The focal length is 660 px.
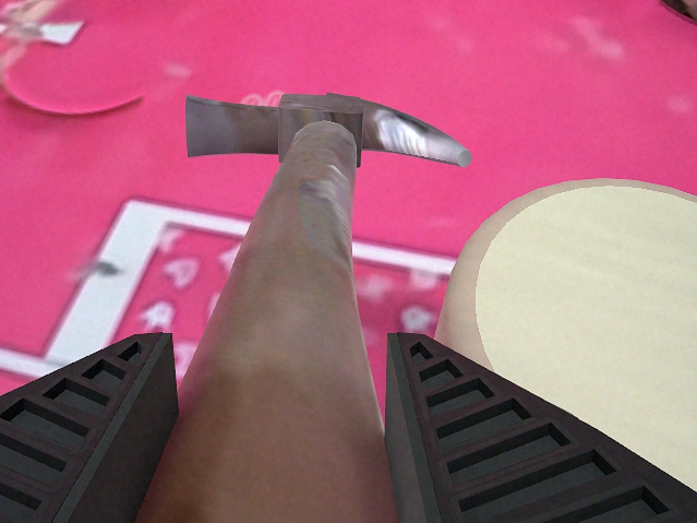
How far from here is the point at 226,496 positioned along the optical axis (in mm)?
61

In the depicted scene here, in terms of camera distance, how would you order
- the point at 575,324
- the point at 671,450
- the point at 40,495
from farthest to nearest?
the point at 575,324
the point at 671,450
the point at 40,495

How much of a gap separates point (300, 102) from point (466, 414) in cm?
19.4

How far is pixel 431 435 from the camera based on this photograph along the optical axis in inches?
2.30

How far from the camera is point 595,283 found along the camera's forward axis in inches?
8.36

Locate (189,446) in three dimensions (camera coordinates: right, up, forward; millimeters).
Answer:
(-17, -20, 70)

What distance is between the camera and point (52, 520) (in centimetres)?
4.8

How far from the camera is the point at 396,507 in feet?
0.226

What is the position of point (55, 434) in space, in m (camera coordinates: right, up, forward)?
(-0.027, -0.016, 0.060)

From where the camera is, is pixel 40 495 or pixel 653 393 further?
pixel 653 393

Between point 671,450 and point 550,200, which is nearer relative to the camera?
point 671,450

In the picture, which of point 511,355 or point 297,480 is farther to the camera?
point 511,355

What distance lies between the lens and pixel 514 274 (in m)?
0.214

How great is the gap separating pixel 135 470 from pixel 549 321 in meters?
0.162

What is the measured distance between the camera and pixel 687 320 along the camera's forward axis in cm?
20.5

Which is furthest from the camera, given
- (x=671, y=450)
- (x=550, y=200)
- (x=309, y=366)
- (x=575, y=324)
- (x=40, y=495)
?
(x=550, y=200)

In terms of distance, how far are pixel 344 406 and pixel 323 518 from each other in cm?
2.1

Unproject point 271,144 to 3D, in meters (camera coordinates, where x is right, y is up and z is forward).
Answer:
(-0.028, 0.042, 0.236)

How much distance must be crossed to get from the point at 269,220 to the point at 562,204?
0.414ft

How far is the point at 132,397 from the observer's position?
0.064 metres

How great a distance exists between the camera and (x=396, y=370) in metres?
0.069

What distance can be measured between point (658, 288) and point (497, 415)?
0.558 feet

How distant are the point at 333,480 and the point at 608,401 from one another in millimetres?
146
